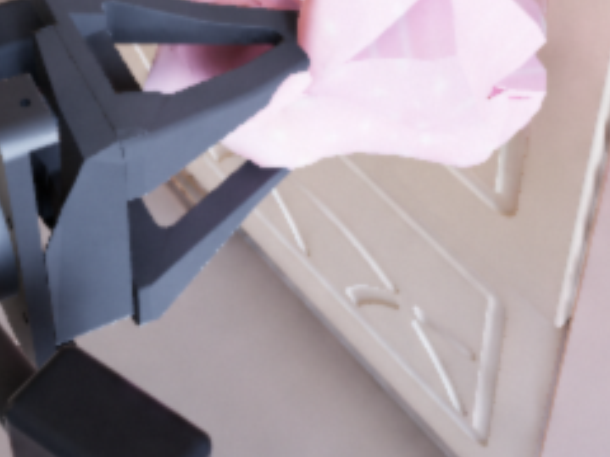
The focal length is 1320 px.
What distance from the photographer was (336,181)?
62.0 cm

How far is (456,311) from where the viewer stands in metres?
0.592

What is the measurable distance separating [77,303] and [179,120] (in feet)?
0.195

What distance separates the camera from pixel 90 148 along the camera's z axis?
30.2 cm

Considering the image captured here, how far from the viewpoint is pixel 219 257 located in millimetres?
897

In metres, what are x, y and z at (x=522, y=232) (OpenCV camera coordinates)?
(0.080, 0.001, 0.487)

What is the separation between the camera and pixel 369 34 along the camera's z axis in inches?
13.50

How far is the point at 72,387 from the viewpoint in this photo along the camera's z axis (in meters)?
0.284

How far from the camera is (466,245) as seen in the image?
1.781 feet

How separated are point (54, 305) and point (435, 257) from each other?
0.883 feet

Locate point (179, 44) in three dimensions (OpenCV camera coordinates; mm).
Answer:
(-34, -50, 354)

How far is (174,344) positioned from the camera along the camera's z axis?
33.97 inches

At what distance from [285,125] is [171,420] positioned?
0.109 meters

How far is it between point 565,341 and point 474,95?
184mm

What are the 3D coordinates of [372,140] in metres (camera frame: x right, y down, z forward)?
(0.019, -0.025, 0.373)

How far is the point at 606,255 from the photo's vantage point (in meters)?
0.449
